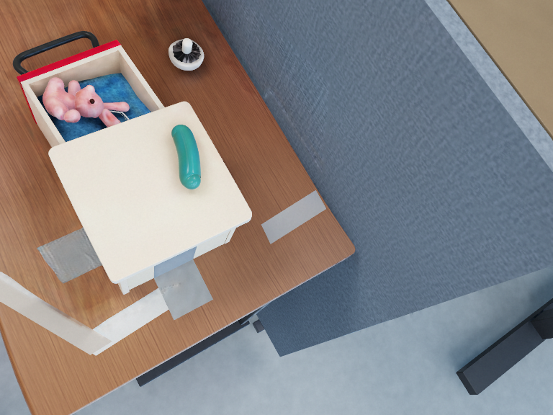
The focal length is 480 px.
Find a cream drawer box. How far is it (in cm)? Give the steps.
Pixel: (134, 204)
Edge pixels: (81, 224), (219, 154)
Size in pixels = sqrt((219 - 81)^2 + (224 - 154)^2) = 155 px
Actual size ≈ 15.2 cm
Distance = focal length * actual size / size in pixels = 480 * 15.2 / 155 = 47.1 cm
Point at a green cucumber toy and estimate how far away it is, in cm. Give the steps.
Pixel: (184, 153)
Edge pixels: (181, 124), (193, 189)
Size in pixels = sqrt((193 - 181)^2 + (189 - 124)^2) = 66 px
Actual size ≈ 6.9 cm
Distance = focal length * actual size / size in pixels = 480 * 6.9 / 66 = 50.2 cm
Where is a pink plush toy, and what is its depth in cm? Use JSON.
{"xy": [62, 103], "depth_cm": 49.9}
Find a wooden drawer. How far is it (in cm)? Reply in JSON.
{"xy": [83, 68], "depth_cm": 53.2}
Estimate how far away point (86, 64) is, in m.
0.530
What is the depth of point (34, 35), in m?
0.620
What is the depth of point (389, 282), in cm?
59.2
